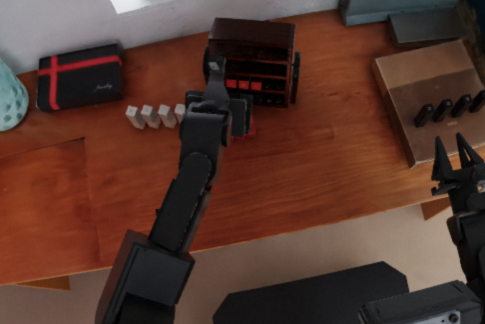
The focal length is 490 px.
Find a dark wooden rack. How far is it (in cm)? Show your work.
Position in the image: (247, 39)
Endpoints: (203, 57), (300, 67)
Span in the image = sqrt((300 - 203)^2 + (67 - 57)^2) = 98 px
Physical span ≈ 19.3 cm
Depth = focal length * physical span / span in the image = 490 * 19.3 / 98 = 96.5 cm
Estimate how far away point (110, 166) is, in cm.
105.2
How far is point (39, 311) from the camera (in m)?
1.703
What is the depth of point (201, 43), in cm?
112.1
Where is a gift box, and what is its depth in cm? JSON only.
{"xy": [69, 87], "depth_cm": 105.5}
